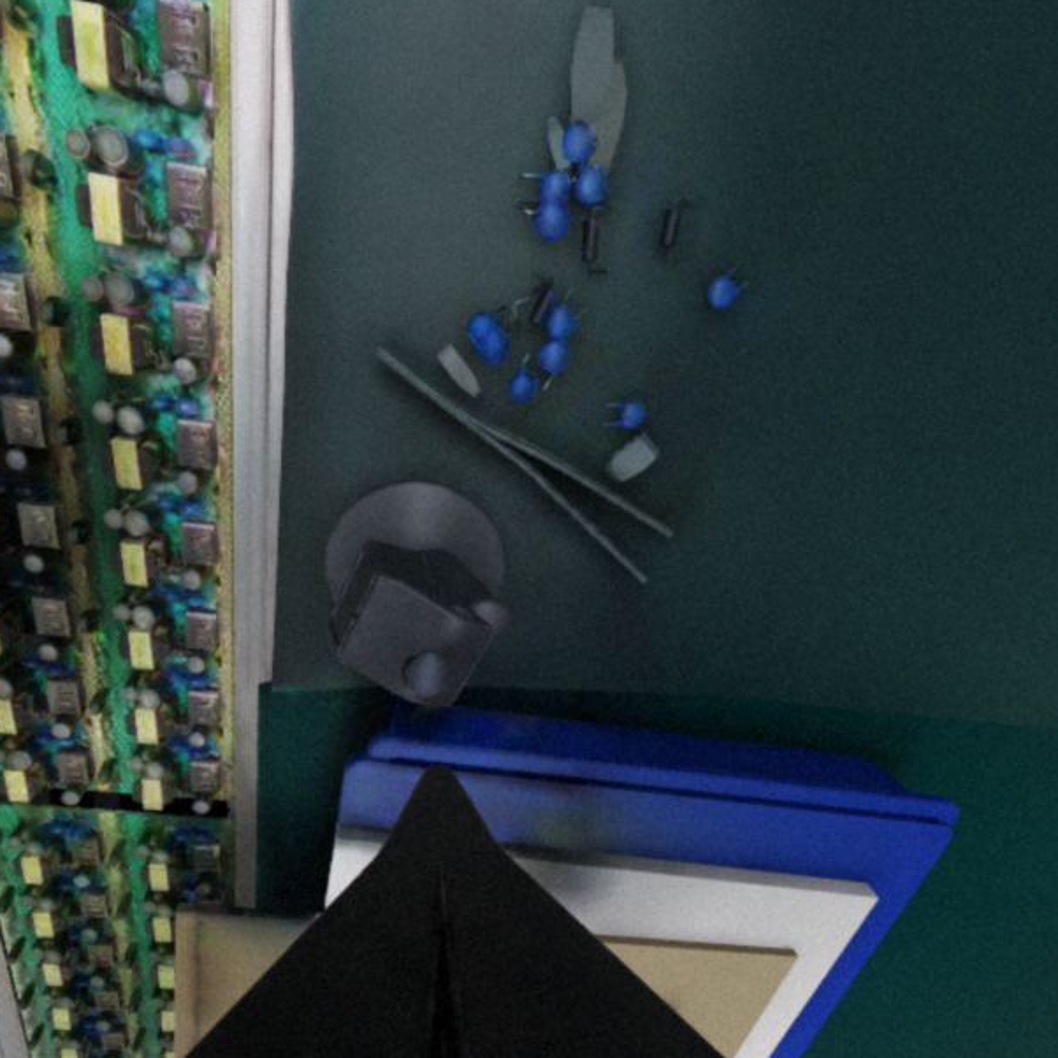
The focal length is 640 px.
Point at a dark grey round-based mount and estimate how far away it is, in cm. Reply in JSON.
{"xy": [401, 582], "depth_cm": 15.1}
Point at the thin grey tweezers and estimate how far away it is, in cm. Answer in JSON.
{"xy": [496, 433], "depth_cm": 17.0}
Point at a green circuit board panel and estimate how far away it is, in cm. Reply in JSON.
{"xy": [13, 260], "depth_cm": 16.5}
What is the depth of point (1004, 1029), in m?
0.331
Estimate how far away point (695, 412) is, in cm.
18.1
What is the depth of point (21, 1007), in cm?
28.2
